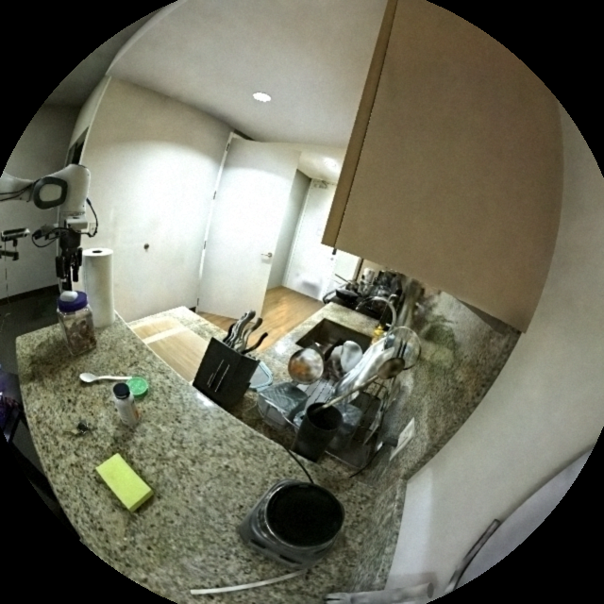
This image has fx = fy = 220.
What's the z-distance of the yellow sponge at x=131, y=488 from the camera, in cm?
22.4 cm
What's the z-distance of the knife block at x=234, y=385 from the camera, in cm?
63.3 cm
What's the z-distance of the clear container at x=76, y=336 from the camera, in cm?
43.9 cm
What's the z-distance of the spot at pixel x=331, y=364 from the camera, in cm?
91.8 cm
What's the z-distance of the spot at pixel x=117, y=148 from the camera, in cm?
109.7 cm
